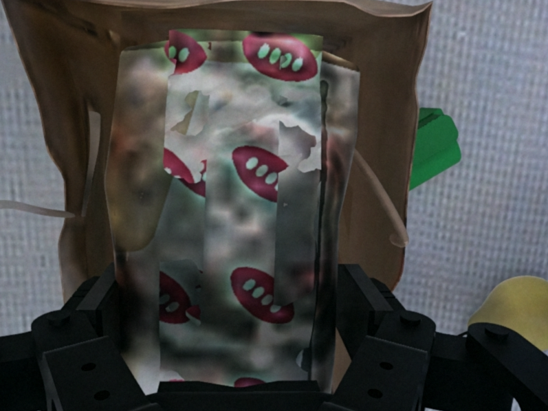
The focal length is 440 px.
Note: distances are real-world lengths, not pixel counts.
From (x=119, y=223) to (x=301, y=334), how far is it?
61mm

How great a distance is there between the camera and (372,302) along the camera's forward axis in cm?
12.2

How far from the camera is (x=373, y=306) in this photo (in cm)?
12.0

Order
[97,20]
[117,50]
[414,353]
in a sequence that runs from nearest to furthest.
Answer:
[414,353] → [97,20] → [117,50]

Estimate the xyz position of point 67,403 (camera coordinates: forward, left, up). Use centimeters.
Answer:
(6.8, 3.2, -3.1)

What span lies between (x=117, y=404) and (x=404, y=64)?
7.32 inches

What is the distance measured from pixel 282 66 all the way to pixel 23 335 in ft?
0.325

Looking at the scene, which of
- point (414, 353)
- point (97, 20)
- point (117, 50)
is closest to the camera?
point (414, 353)

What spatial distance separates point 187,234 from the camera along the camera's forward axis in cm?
12.1

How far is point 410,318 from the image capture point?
10.9cm

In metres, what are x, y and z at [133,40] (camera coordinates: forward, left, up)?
(0.307, 0.099, 0.117)

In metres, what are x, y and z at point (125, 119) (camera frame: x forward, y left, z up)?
(0.124, 0.042, 0.024)

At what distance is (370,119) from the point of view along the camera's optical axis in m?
0.274

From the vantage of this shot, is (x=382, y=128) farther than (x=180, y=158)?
Yes

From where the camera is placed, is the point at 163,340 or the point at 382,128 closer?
the point at 163,340

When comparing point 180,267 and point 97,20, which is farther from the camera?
point 97,20

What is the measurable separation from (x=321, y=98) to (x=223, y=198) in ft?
0.141

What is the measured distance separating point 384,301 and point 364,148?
181 millimetres

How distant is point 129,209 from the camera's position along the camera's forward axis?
0.121 m

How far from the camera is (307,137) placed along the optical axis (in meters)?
0.125

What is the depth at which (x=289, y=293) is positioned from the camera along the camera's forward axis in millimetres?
124

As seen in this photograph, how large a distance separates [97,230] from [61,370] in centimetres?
15.6

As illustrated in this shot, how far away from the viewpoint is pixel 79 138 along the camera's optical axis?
0.613ft
